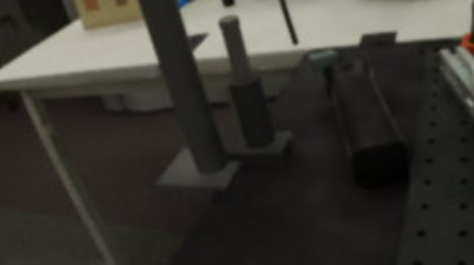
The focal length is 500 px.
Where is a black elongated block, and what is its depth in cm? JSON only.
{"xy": [379, 139], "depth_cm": 34.6}
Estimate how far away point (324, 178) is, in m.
0.38
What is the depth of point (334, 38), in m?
0.69
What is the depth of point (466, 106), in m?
0.39
